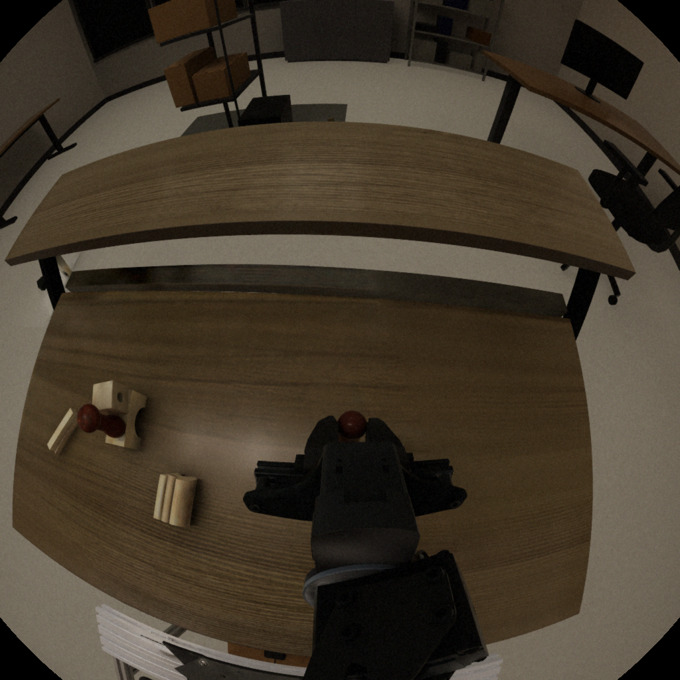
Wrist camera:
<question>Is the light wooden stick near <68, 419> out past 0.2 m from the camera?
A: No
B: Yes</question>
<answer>B</answer>
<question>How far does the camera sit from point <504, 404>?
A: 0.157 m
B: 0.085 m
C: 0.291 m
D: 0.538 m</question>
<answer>C</answer>
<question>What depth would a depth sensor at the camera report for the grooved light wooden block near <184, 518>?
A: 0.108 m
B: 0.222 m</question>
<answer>B</answer>
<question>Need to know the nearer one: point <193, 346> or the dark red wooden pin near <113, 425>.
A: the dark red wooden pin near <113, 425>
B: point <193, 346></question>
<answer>A</answer>
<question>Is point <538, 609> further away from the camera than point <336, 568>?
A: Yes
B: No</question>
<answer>A</answer>
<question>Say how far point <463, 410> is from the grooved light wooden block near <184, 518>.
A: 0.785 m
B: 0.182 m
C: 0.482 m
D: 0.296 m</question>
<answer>D</answer>
